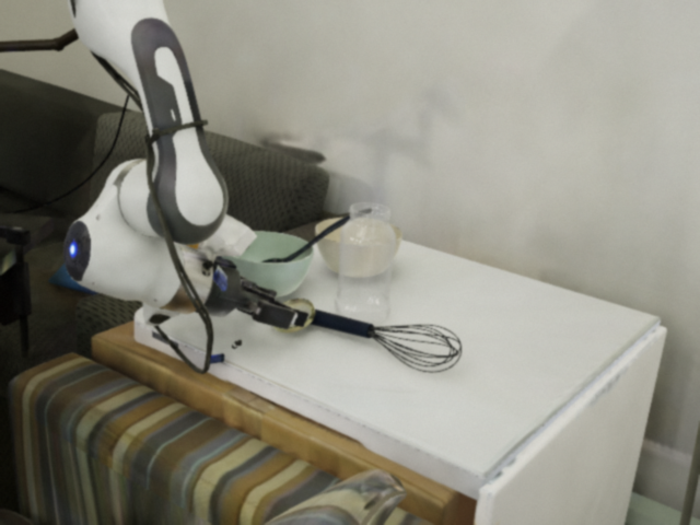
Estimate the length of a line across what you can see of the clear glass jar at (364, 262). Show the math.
Physical size ≈ 7.9 cm
Opposite edges: (339, 260), (392, 265)
Apparent size = √((392 - 339)² + (265 - 260)²) = 53 px
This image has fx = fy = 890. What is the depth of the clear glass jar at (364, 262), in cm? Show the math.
Distance = focal length · physical size / apparent size = 890 · 7.9 / 53 = 132.7 cm
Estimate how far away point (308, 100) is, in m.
2.038
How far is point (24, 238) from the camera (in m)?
1.341
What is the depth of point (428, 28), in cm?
180.6
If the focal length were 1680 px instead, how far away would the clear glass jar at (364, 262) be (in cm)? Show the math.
Distance = focal length · physical size / apparent size = 1680 · 7.9 / 53 = 250.4 cm
